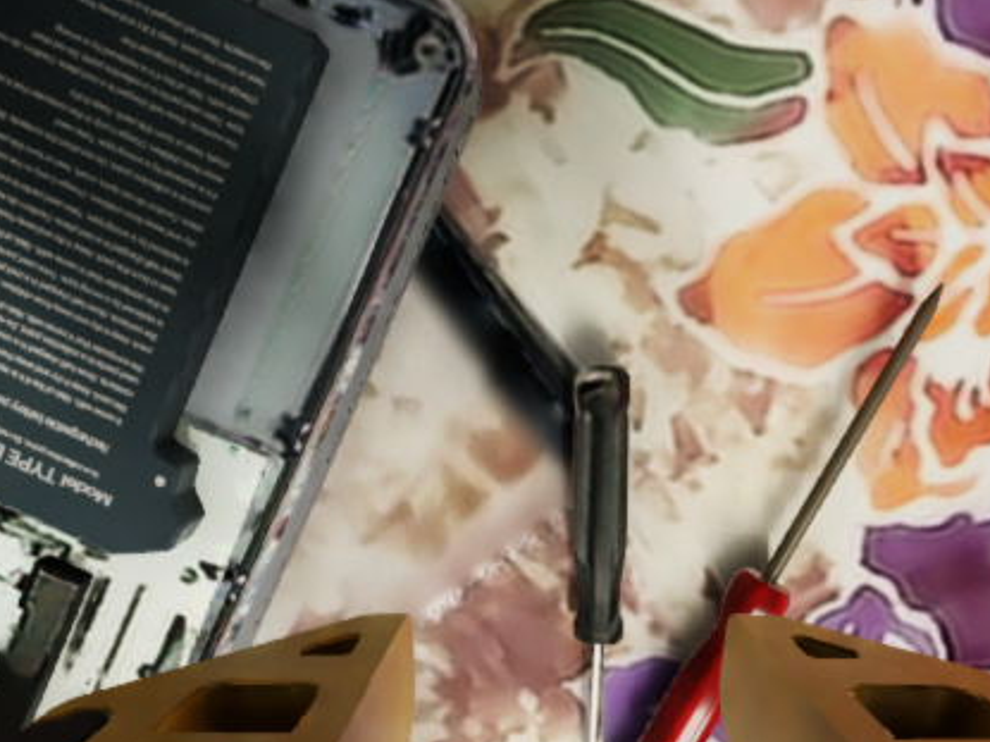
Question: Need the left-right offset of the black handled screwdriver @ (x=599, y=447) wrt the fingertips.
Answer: Right: 0.9 centimetres.

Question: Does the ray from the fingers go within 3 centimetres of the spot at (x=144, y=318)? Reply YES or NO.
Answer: NO.

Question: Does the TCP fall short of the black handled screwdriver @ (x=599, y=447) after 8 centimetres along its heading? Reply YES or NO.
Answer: NO.

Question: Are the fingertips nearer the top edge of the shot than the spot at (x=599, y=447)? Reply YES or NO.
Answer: NO.

